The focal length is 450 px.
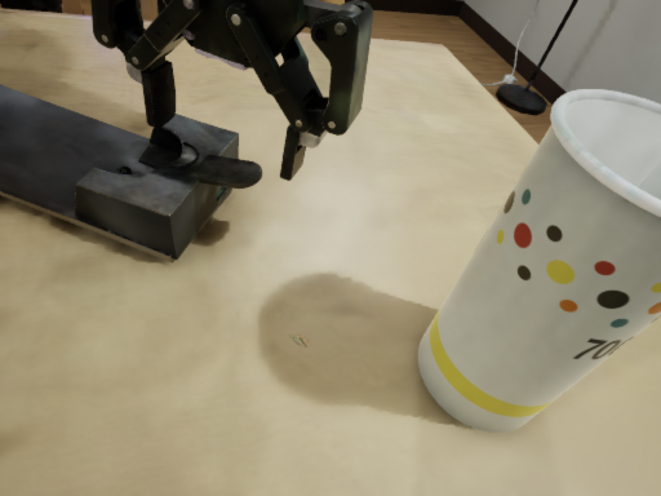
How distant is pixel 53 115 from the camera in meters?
0.367

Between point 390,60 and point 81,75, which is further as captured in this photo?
point 390,60

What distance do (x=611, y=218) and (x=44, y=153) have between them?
0.369 metres

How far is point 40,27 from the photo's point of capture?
1.613ft

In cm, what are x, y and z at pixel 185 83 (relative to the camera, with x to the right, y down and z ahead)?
(-15.1, -17.1, 47.1)

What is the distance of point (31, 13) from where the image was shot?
51.0cm

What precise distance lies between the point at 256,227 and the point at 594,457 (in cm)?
26.8

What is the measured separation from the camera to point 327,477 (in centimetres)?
23.4

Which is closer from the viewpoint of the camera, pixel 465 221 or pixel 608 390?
pixel 608 390

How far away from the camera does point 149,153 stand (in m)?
0.355

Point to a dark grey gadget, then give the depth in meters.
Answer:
(149,206), 0.272 meters

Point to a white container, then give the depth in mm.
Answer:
[538,291], 191 mm

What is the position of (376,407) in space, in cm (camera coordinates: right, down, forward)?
(2.7, 9.3, 26.5)

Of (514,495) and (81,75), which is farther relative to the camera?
(81,75)

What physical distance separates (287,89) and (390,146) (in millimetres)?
248

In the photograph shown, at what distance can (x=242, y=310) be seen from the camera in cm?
29.3

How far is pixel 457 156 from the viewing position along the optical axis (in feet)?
1.556

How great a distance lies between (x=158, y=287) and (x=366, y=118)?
11.83 inches

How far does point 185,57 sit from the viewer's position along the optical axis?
0.508m
